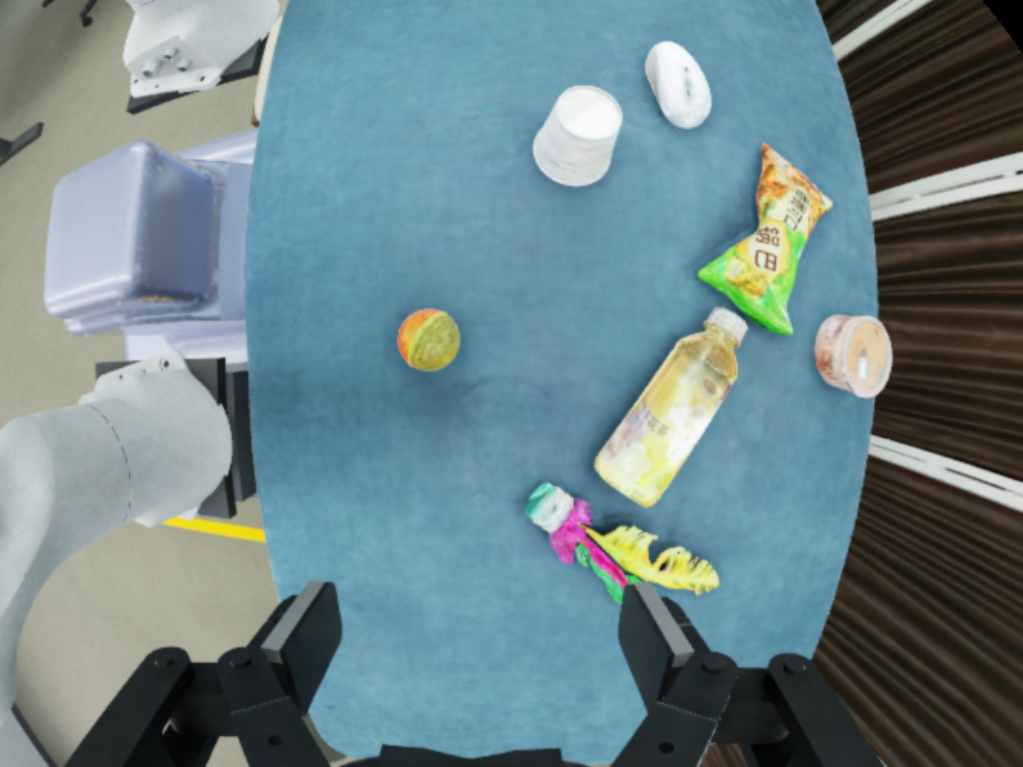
### Let's figure out how wide the small orange green ball near (439, 342) is. Answer in metres.
0.051

### Estimate how far from the lens the white cup near (571, 155) is. Answer in metres.
0.321

